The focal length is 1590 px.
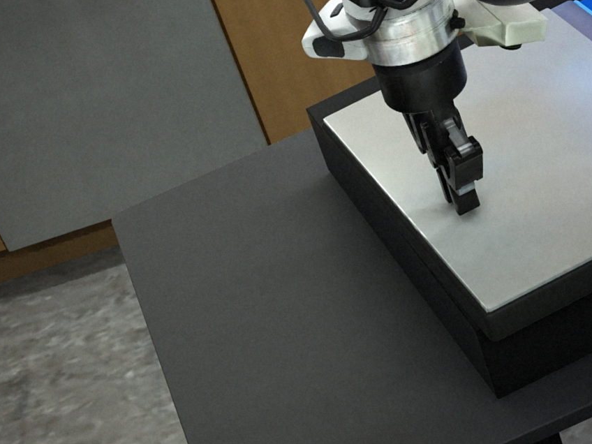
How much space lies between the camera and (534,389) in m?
1.424

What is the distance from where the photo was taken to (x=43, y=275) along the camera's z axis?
10.356ft

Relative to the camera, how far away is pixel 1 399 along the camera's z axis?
289.3cm

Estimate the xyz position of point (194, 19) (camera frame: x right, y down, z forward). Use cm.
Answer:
(-17.8, -35.4, 278.5)

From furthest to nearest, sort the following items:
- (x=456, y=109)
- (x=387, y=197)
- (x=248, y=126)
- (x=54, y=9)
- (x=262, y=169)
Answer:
(x=248, y=126) → (x=54, y=9) → (x=262, y=169) → (x=387, y=197) → (x=456, y=109)

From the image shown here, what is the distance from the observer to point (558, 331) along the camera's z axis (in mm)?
1406

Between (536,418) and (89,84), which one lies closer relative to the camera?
(536,418)

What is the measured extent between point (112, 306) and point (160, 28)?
0.557m

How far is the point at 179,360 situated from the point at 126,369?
125.9cm

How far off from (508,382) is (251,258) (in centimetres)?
38.8

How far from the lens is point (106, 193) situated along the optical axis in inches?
117.16

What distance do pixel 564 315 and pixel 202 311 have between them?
1.393 feet

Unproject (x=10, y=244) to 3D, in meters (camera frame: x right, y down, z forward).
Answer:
(-0.544, 0.043, 3.020)

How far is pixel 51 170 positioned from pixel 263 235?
4.188ft

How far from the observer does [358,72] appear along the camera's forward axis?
290.1 cm

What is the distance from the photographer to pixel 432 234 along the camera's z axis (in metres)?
1.431

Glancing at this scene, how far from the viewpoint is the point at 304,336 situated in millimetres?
1579

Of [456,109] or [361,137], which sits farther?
[361,137]

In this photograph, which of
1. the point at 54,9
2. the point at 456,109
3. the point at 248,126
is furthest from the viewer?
the point at 248,126

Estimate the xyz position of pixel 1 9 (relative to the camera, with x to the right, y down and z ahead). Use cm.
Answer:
(-50.8, -36.6, 273.1)

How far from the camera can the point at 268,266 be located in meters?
1.687

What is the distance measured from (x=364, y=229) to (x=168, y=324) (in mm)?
230

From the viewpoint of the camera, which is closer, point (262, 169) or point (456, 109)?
point (456, 109)
